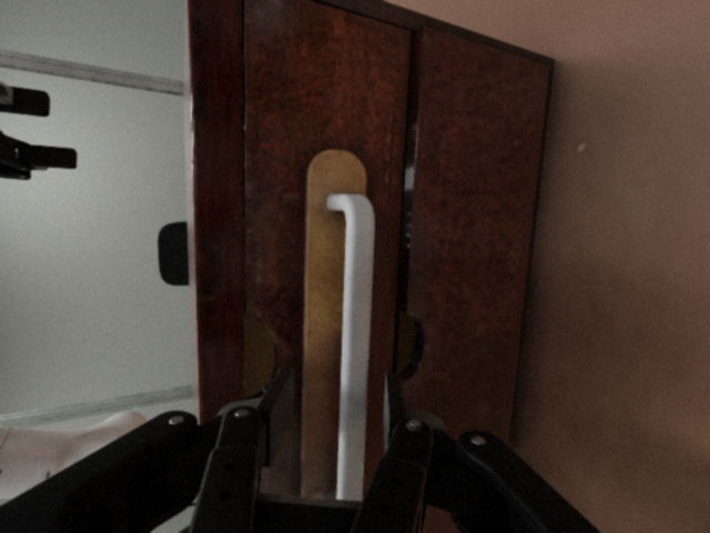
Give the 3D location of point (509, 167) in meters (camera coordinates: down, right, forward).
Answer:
(-0.059, 0.091, 0.209)

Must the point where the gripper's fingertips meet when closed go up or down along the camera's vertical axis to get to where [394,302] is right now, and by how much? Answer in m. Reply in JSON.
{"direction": "up", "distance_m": 0.036}

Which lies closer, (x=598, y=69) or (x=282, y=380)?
(x=282, y=380)

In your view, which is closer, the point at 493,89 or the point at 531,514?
the point at 531,514

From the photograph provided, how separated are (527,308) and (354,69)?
188mm

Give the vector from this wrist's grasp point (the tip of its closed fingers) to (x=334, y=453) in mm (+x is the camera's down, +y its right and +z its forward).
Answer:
(44, -4, 29)

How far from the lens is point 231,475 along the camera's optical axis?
0.269 ft

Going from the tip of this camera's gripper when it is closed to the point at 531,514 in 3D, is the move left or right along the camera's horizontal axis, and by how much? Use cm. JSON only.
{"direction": "right", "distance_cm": 4.7}

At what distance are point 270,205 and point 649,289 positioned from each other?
0.194 metres

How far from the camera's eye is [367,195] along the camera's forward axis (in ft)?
0.590

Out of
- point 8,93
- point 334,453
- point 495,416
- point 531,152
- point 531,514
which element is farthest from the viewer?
point 8,93

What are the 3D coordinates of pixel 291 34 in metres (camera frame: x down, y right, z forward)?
(-0.100, -0.028, 0.153)

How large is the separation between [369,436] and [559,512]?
136 mm

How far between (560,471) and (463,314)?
12.4 centimetres

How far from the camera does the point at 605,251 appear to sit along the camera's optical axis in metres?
0.200

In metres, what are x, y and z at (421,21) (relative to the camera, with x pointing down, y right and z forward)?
(-0.123, 0.033, 0.178)

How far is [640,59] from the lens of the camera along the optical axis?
18.2 cm

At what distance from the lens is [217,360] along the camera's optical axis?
160 millimetres

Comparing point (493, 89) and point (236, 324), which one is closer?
point (236, 324)

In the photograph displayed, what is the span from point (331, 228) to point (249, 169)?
45 millimetres

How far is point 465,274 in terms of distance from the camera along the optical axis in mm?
207

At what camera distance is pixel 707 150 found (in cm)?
16.0

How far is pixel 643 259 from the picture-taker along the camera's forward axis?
183 mm

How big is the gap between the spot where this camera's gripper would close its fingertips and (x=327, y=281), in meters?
0.050

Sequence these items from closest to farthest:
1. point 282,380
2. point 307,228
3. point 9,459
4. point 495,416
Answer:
point 282,380, point 307,228, point 495,416, point 9,459

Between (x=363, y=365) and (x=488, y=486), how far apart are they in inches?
2.62

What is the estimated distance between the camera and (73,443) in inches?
26.40
